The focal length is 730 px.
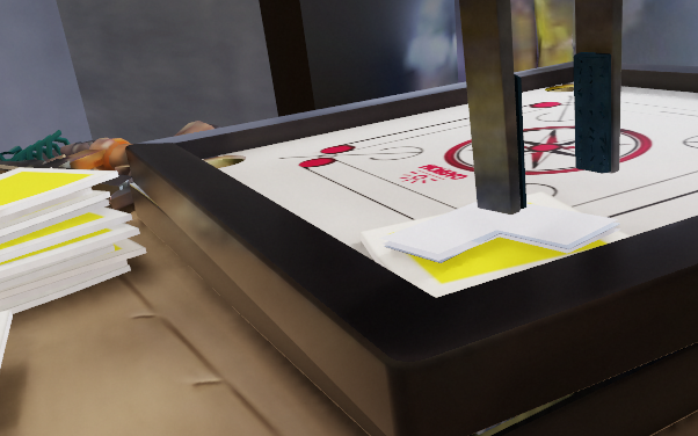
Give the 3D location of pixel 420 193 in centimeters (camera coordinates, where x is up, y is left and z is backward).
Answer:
(1.5, -4.4, -44.6)

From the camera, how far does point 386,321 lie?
238mm

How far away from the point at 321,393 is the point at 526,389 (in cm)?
12.5

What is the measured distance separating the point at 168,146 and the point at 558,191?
330 mm

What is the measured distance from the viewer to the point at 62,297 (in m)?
0.49

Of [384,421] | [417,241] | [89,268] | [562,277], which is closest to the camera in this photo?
[384,421]

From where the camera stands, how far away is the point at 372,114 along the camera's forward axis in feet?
2.26

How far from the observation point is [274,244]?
12.98 inches

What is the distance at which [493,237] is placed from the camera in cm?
33.0

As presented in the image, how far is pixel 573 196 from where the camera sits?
0.40 metres

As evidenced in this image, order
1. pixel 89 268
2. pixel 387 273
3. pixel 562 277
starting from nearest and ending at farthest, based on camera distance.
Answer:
pixel 562 277 → pixel 387 273 → pixel 89 268

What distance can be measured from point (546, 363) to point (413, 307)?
4.8 centimetres

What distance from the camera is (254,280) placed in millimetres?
335

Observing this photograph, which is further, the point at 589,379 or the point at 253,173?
the point at 253,173

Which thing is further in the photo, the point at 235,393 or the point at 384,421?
the point at 235,393

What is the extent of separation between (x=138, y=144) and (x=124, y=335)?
0.841 ft

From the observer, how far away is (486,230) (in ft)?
1.09

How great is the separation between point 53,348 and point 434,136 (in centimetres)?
33.2

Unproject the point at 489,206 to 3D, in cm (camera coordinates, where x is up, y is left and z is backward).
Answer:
(0.4, -5.8, -30.1)

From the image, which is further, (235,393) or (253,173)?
(253,173)

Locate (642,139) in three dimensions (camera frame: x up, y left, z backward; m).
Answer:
(0.054, -0.204, -0.503)

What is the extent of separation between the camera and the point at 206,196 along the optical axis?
0.43 meters

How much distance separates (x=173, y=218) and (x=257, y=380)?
0.18m
